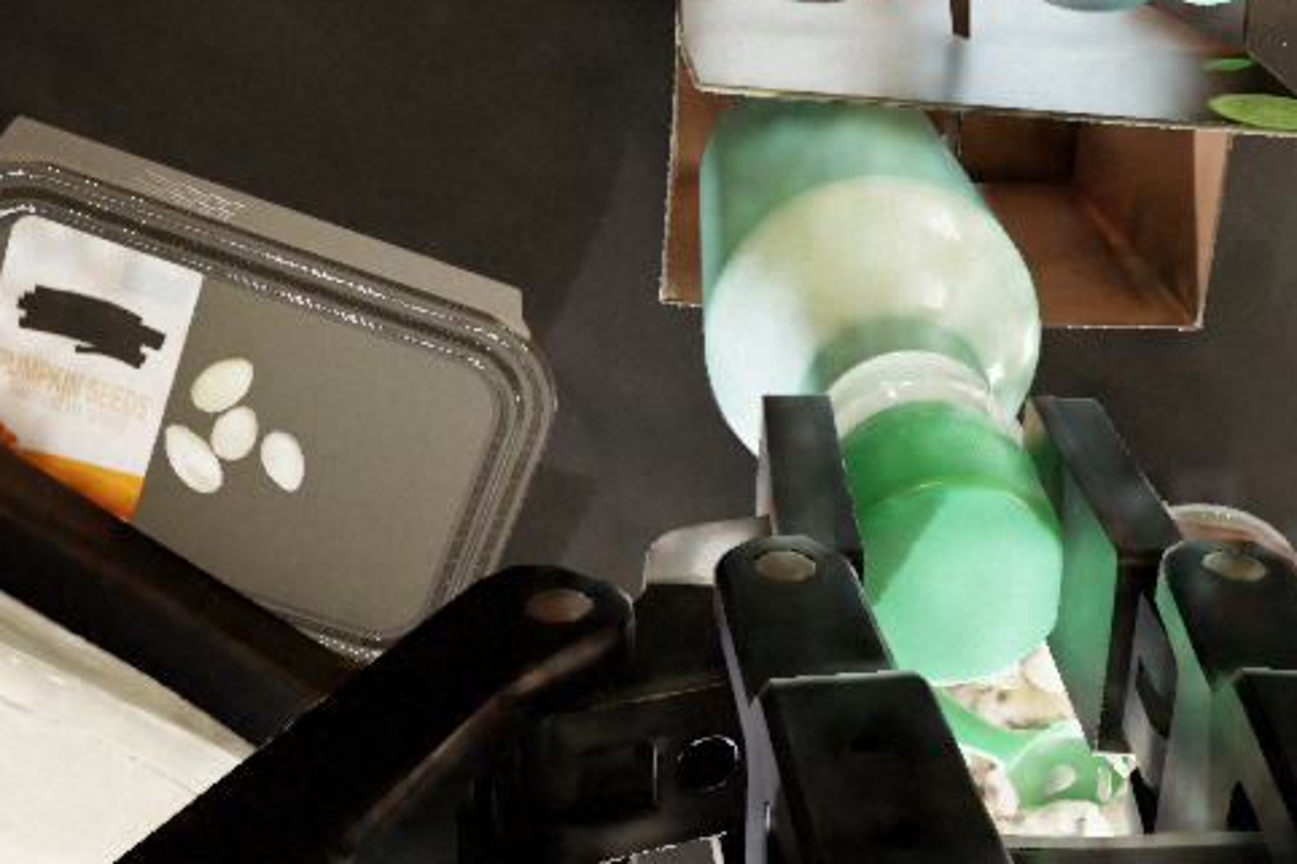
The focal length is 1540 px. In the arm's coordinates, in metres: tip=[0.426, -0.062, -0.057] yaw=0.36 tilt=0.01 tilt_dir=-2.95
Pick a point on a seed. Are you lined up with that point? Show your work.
Seed: at (216, 388)
Where the gripper would land: (907, 423)
Gap right in the picture ≈ -0.158 m
Gap up in the picture ≈ -0.094 m, ignoring height (the point only appears above the landing spot because of the viewpoint)
Picture right, in the arm's axes = (cos(yaw), sin(yaw)) = (cos(0.36), sin(0.36)) = (0.936, 0.352)
Picture up, in the arm's axes = (-sin(yaw), cos(yaw)) = (-0.352, 0.936)
Move = gap right × picture right + gap up × picture up = -0.158 × (0.936, 0.352) + (-0.094) × (-0.352, 0.936) = (-0.115, -0.144) m
Target = tip + move = (0.426, -0.062) + (-0.115, -0.144) = (0.311, -0.206) m
Distance to move = √((-0.115)² + (-0.144)²) = 0.184 m
Lined up (within 0.02 m)? 0.184 ≥ 0.02, so no
